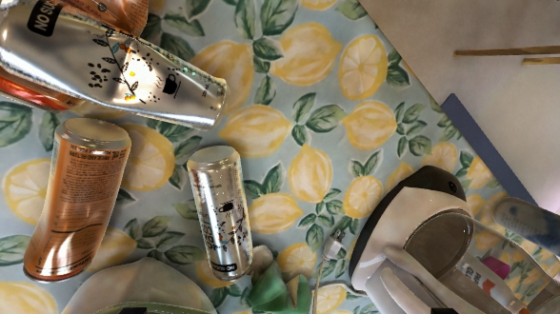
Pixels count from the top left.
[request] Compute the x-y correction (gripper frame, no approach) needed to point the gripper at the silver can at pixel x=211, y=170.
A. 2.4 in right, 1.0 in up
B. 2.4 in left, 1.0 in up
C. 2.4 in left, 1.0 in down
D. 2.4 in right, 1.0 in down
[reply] B
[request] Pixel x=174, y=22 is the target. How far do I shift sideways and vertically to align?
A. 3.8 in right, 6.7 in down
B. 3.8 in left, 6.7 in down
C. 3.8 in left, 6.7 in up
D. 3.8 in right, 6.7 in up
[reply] C
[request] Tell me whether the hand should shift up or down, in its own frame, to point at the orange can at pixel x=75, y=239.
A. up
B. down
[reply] B
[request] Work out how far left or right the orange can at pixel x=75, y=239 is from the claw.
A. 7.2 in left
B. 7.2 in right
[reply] A
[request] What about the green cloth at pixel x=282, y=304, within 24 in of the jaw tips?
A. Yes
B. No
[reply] A
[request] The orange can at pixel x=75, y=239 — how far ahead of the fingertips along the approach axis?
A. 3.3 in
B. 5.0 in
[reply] B
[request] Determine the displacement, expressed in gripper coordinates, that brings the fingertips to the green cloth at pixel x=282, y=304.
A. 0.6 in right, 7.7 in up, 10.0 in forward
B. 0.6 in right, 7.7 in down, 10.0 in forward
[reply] B
